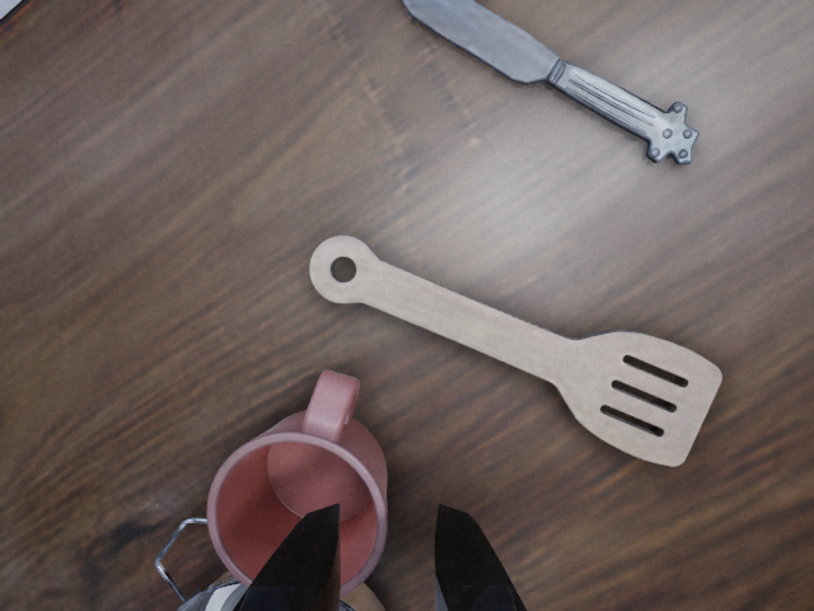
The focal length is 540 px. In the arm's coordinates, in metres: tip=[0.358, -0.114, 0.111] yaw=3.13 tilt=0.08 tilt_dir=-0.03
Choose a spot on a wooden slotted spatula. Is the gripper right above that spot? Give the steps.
Wooden slotted spatula: at (433, 304)
Where the gripper would land: (403, 461)
Offset right in the image ≈ 0.011 m
Offset up in the image ≈ 0.064 m
Image right, in the arm's axes = (cos(yaw), sin(yaw)) = (cos(3.13), sin(3.13)) = (-1.000, 0.012)
Image up, in the arm's axes = (-sin(yaw), cos(yaw)) = (-0.012, -1.000)
Move = offset right × image right + offset up × image up = 0.011 × (-1.000, 0.012) + 0.064 × (-0.012, -1.000) = (-0.012, -0.064) m
New position = tip + move = (0.358, -0.114) + (-0.012, -0.064) = (0.346, -0.178) m
Distance to move = √((-0.012)² + (-0.064)²) = 0.065 m
Lined up (within 0.02 m)? 0.065 ≥ 0.02, so no
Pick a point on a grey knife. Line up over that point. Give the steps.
Grey knife: at (504, 59)
Where the gripper would land: (403, 461)
Offset right in the image ≈ 0.035 m
Offset up in the image ≈ 0.149 m
Image right, in the arm's axes = (cos(yaw), sin(yaw)) = (cos(3.13), sin(3.13)) = (-1.000, 0.012)
Image up, in the arm's axes = (-sin(yaw), cos(yaw)) = (-0.012, -1.000)
Move = offset right × image right + offset up × image up = 0.035 × (-1.000, 0.012) + 0.149 × (-0.012, -1.000) = (-0.037, -0.149) m
New position = tip + move = (0.358, -0.114) + (-0.037, -0.149) = (0.321, -0.263) m
Distance to move = √((-0.037)² + (-0.149)²) = 0.154 m
Already lined up (within 0.02 m)? 0.154 ≥ 0.02, so no
